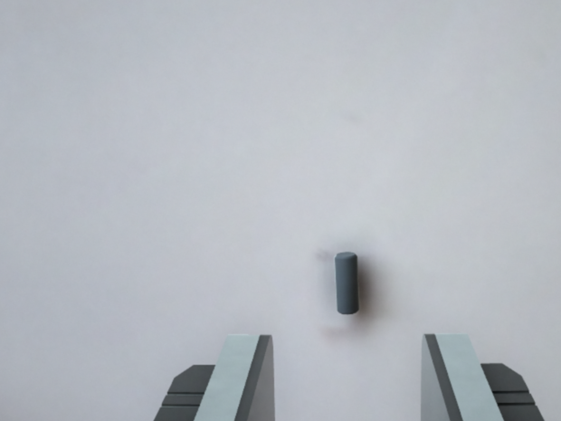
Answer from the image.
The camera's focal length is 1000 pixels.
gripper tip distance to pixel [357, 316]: 66 millimetres
